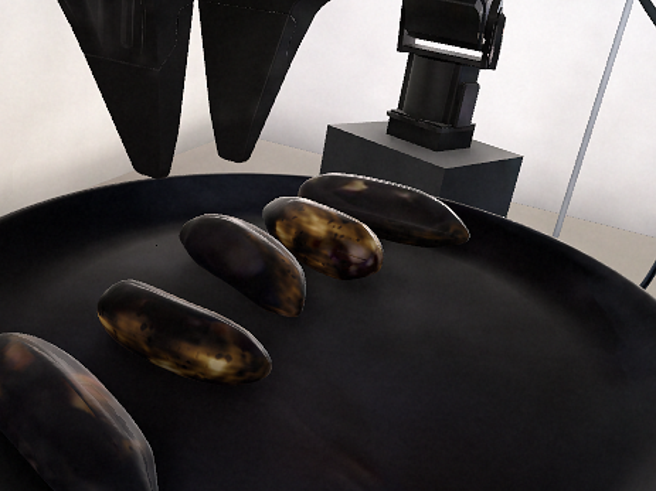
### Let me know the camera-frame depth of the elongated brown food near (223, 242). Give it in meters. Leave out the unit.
0.284

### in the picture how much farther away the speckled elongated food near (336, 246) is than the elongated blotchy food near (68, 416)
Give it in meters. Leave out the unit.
0.124

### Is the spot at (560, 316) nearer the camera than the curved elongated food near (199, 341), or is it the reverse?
curved elongated food near (199, 341)

